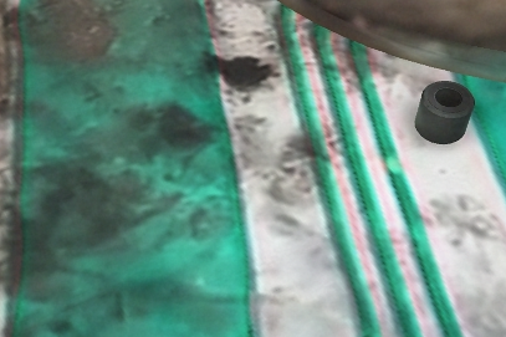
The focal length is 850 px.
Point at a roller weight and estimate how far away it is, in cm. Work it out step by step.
Pixel: (443, 117)
Edges: (435, 142), (453, 82)
Size in pixels = sqrt((453 - 435)**2 + (142 - 82)**2) = 63 px
Real size ~ 2.3 cm
Depth = focal length * real size / size in pixels = 850 * 2.3 / 63 = 31.0 cm
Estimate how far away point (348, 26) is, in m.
0.341
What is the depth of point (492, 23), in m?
0.315
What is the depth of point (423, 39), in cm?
32.6
